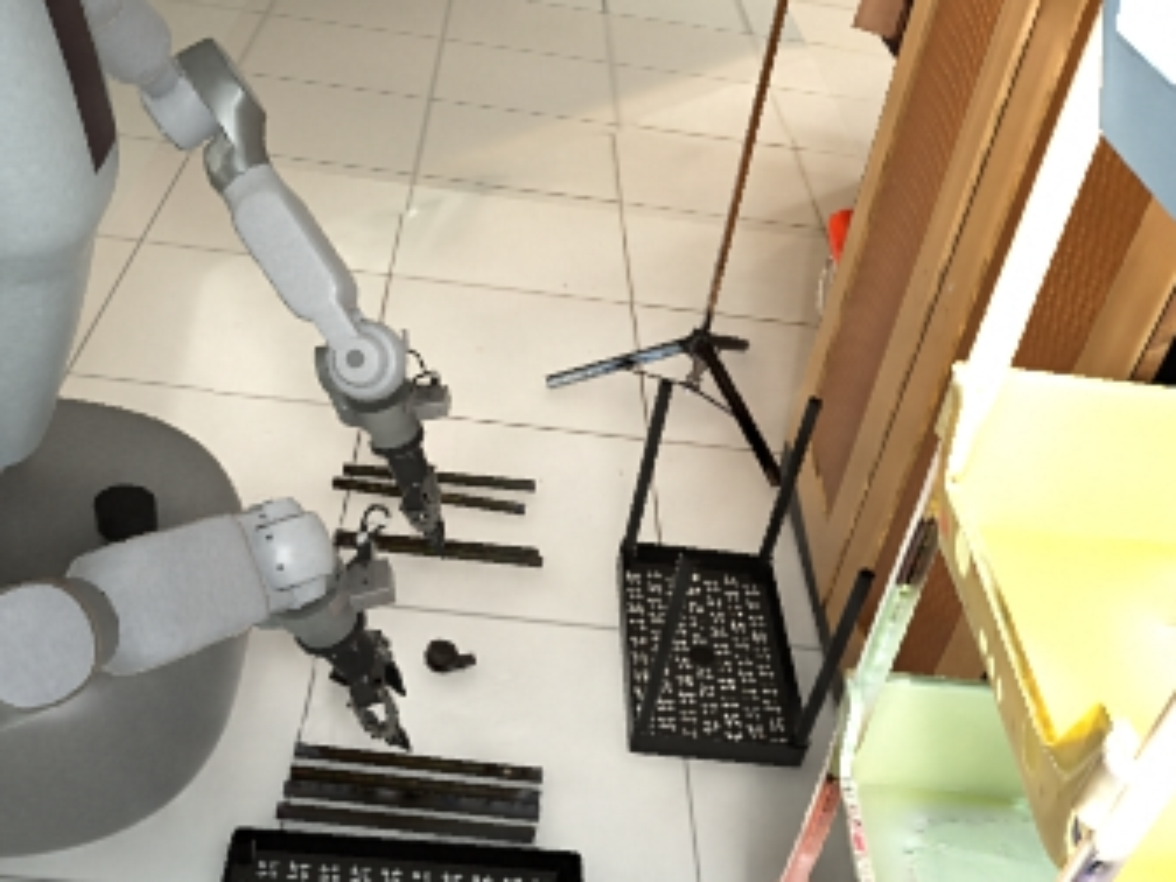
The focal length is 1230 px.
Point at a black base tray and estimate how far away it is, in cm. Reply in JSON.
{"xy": [701, 747], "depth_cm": 145.6}
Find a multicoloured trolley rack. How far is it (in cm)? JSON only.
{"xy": [1163, 740], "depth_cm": 51.4}
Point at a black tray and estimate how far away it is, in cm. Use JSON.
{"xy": [477, 855], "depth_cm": 129.8}
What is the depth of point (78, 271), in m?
1.034
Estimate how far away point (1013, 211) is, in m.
1.135
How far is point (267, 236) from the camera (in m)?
1.402
